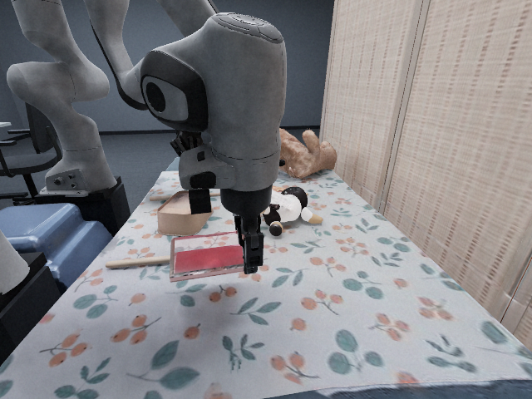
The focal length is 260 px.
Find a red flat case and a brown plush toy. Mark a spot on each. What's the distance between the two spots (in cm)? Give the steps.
Red flat case: pixel (227, 249), depth ≈ 45.0 cm
Brown plush toy: pixel (303, 162), depth ≈ 100.3 cm
Gap in the image plane ≈ 30.9 cm
Depth gap = 100.3 - 45.0 = 55.3 cm
Straight-line distance = √(gap in the image plane² + depth gap²) = √(30.9² + 55.3²) = 63.3 cm
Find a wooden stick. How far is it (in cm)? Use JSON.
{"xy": [135, 261], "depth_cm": 55.4}
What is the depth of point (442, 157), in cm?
72.8
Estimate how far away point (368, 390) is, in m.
0.338
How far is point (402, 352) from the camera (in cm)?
38.4
